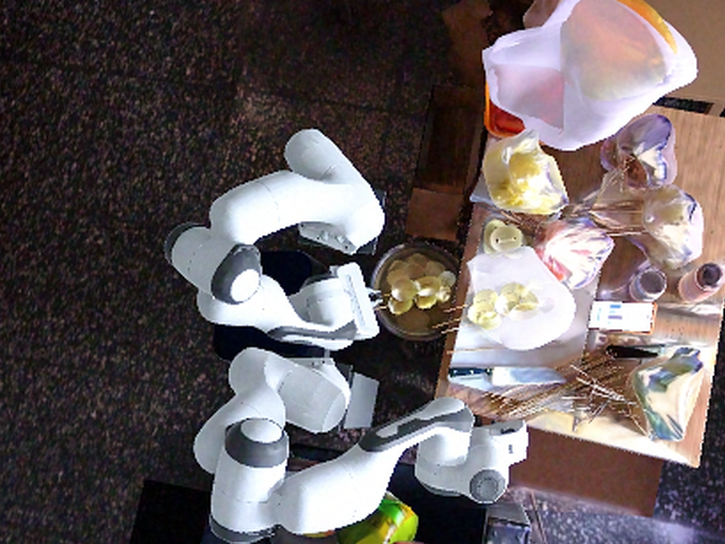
So how far away from us is the phone at (612, 316) in this picture?
1. 2.69 m
2. 1.80 m
2
From the camera's point of view, is the large translucent plastic bag at (569, 71) more than 1 m away?
1. No
2. Yes
2
Tell me the distance from the viewpoint to the skewer at (419, 286).
1. 2.07 m
2. 1.38 m
1
Which of the two, the spot at (520, 305) or the spot at (41, 365), is further from the camera?
1. the spot at (520, 305)
2. the spot at (41, 365)
2
Say whether the spot at (385, 527) sits closer to the lens than the spot at (9, 436) does.
1. No
2. Yes
2
